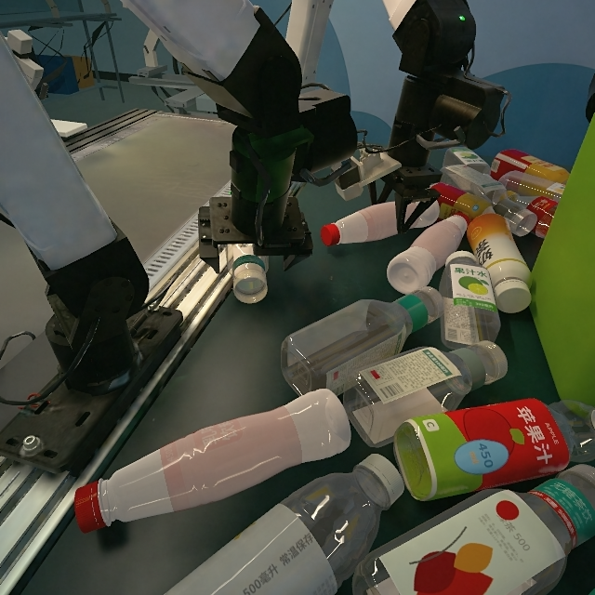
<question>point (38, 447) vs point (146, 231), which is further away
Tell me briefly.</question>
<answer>point (146, 231)</answer>
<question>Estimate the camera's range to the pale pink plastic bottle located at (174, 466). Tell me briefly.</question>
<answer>29.3 cm.</answer>
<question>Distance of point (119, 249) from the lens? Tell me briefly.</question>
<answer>I'd say 31.0 cm.</answer>
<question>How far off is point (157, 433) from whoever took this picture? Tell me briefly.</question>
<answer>It's about 37.1 cm away.</answer>
